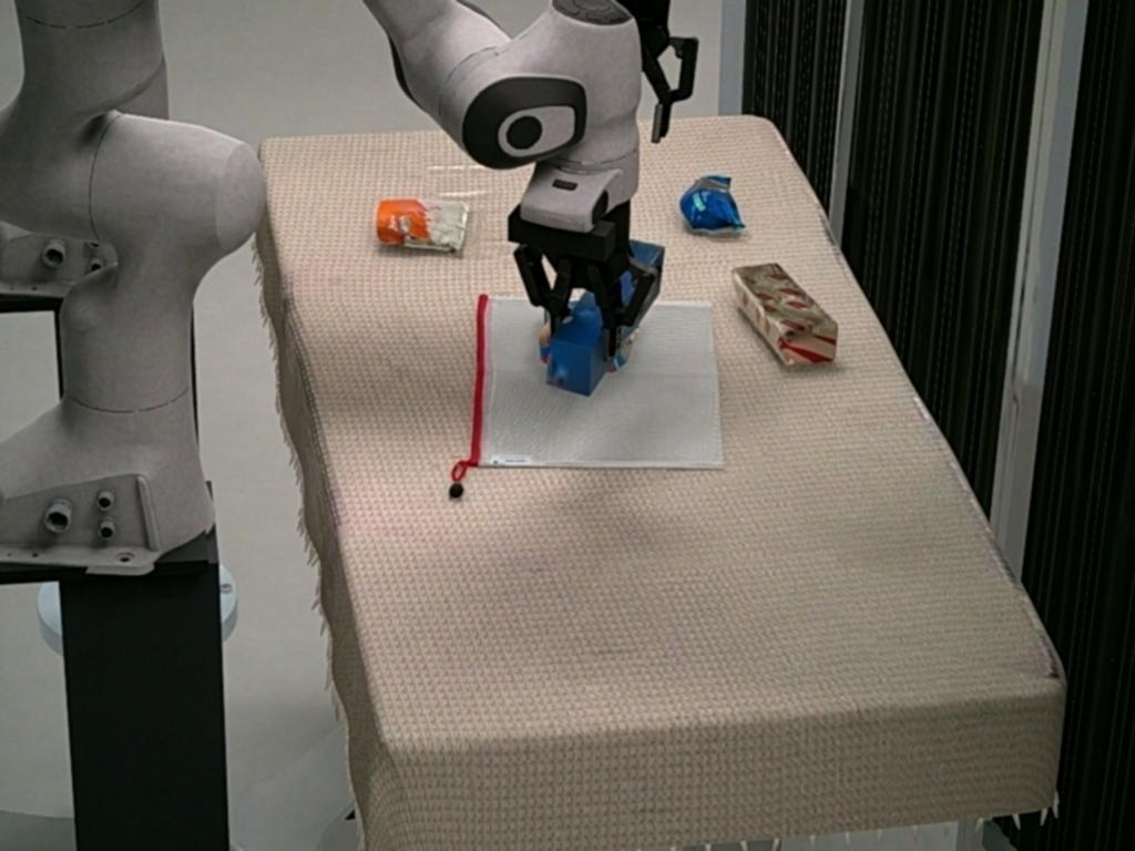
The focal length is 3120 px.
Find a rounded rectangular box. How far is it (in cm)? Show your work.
Location: (803, 318)
Opposite edges: (761, 332), (807, 294)
Apparent size = sqrt((807 - 761)^2 + (332 - 294)^2) = 60 px
Physical size: about 5.9 cm
Depth = focal length * physical size / apparent size = 3120 * 5.9 / 60 = 306.8 cm
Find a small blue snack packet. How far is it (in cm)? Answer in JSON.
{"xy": [714, 201], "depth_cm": 329.1}
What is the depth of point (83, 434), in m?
2.674
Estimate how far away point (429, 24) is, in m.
2.666
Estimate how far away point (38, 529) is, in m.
2.703
